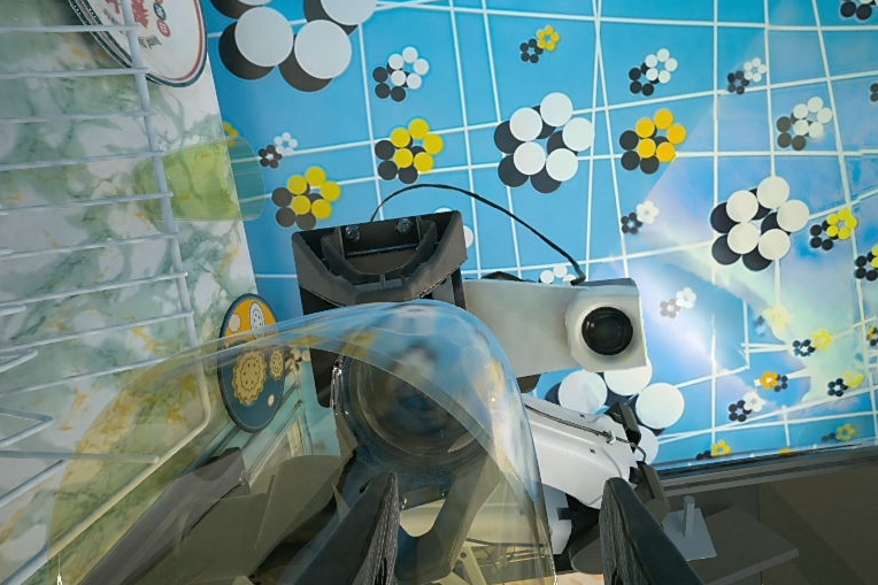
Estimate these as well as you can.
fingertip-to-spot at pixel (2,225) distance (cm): 39.3
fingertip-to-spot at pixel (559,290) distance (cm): 12.7
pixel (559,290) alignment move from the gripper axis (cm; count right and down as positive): 2.6, 2.1
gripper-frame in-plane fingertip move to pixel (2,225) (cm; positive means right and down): -32.6, 3.3
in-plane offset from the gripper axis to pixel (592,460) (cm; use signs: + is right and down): 7.4, 22.3
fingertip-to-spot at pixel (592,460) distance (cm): 31.6
